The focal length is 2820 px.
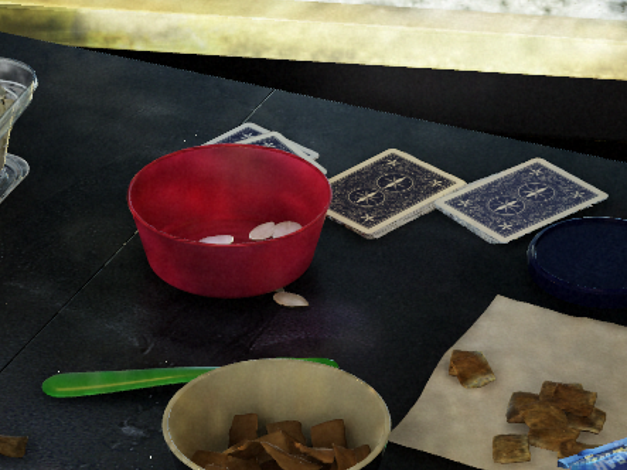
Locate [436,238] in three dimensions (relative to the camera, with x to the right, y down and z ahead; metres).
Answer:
(0.073, 0.002, 1.678)

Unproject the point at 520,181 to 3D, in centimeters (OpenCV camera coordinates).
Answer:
(12.7, -3.3, 172.8)

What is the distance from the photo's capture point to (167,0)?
6.495 ft

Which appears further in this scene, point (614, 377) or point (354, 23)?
point (354, 23)

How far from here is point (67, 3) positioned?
6.478ft

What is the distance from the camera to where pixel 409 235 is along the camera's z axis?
168.1 cm

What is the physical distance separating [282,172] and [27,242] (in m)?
0.16

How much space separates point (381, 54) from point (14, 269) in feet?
1.34

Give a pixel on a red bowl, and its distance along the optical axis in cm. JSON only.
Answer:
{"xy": [225, 198], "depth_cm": 169.2}

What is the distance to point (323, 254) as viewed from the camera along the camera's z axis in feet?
5.46

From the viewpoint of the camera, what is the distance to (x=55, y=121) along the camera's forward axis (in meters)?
1.80

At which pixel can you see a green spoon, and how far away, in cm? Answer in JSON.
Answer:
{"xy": [108, 381], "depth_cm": 153.3}

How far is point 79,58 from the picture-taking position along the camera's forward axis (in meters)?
1.88

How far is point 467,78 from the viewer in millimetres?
1968

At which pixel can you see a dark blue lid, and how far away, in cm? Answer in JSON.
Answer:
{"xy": [562, 266], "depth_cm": 163.3}

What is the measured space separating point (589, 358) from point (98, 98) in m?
0.43

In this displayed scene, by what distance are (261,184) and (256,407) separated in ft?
0.86

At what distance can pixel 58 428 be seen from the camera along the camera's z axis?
1.51 meters

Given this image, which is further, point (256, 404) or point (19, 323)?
point (19, 323)

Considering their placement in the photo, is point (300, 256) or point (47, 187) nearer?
point (300, 256)
